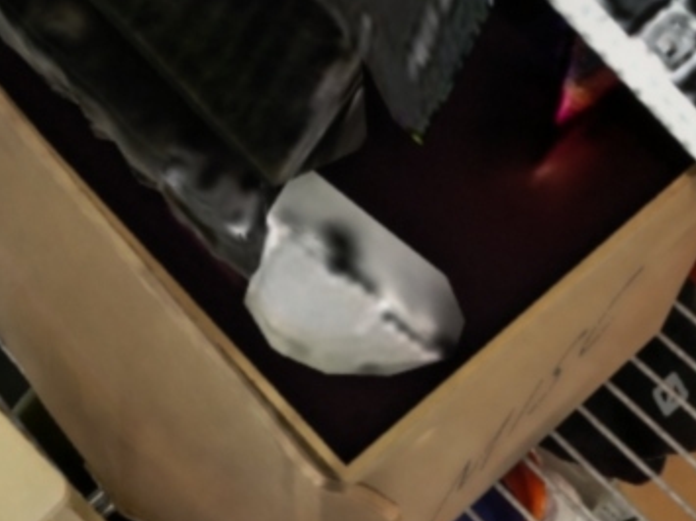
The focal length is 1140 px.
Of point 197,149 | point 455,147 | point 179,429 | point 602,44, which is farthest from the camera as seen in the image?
point 179,429

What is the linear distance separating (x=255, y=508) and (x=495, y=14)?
0.730 ft

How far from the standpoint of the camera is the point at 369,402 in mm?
389

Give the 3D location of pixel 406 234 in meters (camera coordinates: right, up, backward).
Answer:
(0.021, 0.010, -0.418)

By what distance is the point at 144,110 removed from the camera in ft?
1.27

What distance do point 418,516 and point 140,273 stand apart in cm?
17.2

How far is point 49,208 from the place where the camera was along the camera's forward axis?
17.71 inches

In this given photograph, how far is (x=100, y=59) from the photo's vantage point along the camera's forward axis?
1.300 ft

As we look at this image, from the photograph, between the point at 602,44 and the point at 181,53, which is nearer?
the point at 181,53

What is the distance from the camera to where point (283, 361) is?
1.305 feet

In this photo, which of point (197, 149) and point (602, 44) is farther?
point (602, 44)

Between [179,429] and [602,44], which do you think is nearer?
[602,44]

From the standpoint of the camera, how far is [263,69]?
15.02 inches

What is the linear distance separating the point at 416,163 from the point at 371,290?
0.234 ft

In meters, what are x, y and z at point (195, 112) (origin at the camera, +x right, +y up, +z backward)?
(-0.052, 0.051, -0.390)

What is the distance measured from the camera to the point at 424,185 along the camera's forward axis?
0.43 m

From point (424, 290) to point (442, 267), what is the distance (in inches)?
0.70

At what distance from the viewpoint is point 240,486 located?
46.2 cm

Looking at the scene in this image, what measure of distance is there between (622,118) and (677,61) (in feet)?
0.14

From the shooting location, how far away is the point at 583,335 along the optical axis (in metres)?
0.47

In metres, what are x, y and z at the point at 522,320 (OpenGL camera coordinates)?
(0.059, -0.020, -0.391)

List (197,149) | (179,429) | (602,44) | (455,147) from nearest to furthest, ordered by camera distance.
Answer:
(197,149) < (602,44) < (455,147) < (179,429)

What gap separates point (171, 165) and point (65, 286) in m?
0.12
